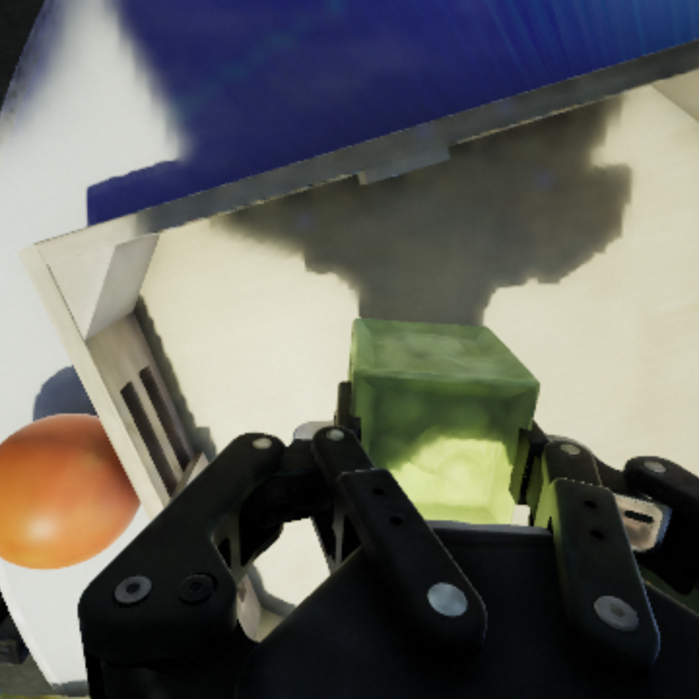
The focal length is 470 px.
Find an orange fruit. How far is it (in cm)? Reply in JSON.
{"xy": [68, 465], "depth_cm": 20.3}
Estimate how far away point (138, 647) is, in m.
0.070
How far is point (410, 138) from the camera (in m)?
0.163
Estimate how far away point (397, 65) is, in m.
0.203
